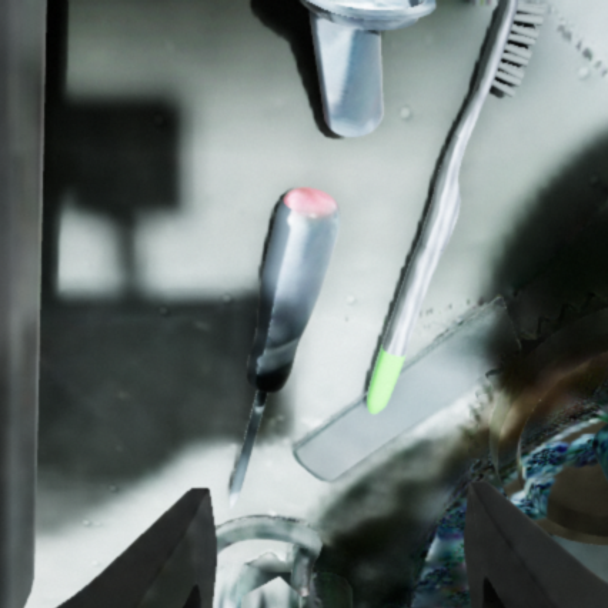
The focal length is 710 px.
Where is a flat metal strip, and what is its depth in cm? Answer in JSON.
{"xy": [456, 357], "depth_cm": 32.8}
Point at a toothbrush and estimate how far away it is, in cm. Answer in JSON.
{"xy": [438, 214], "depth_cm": 28.1}
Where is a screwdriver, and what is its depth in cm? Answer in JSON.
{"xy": [304, 221], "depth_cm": 26.9}
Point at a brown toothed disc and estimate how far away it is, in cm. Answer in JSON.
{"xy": [595, 465], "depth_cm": 35.6}
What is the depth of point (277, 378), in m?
0.310
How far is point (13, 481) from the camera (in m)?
0.240
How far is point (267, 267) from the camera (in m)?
0.286
